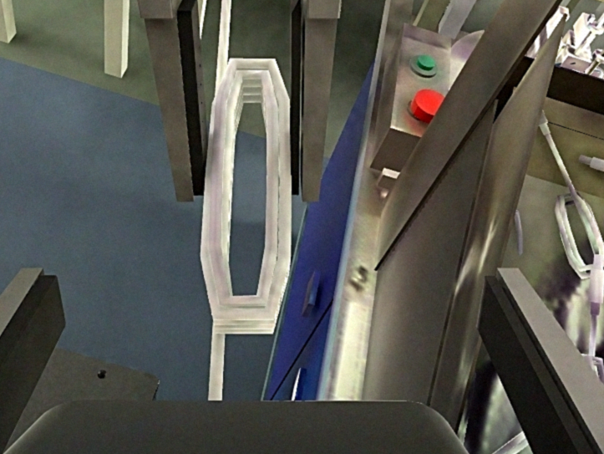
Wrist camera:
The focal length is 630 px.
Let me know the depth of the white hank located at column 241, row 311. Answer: Estimated at 13.2 centimeters.
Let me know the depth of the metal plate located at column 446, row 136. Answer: Estimated at 49.7 centimeters.
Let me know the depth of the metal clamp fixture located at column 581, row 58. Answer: Estimated at 70.9 centimeters.
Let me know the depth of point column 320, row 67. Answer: Estimated at 13.3 centimeters.
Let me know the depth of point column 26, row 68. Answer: Estimated at 138.6 centimeters.
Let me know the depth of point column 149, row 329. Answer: Estimated at 112.7 centimeters.
